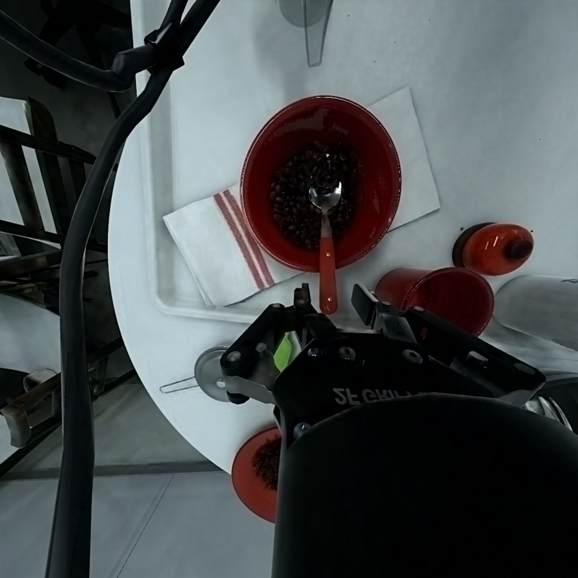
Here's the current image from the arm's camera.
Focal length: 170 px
### How far is the red handled spoon located at column 330, row 296 from where the picture was taken? No need to be exact. Tell me briefly.
Roughly 0.17 m from the viewpoint.

### How far away does pixel column 265, row 427 sit from the point where this was shot? No need to be exact. Answer in a sentence.
That's 0.32 m.

### Distance between the red handled spoon located at column 330, row 296 and pixel column 576, row 253 please
No need to be exact. Tell me briefly.
Around 0.36 m.

### Which one is farther, camera-wise: pixel column 360, row 384 or pixel column 356, row 198? Answer in a sentence.
Pixel column 356, row 198 is deeper.

### Which is closer to the camera if you compare pixel column 506, row 68 and pixel column 576, row 253? Answer in a sentence.
Pixel column 506, row 68 is closer.

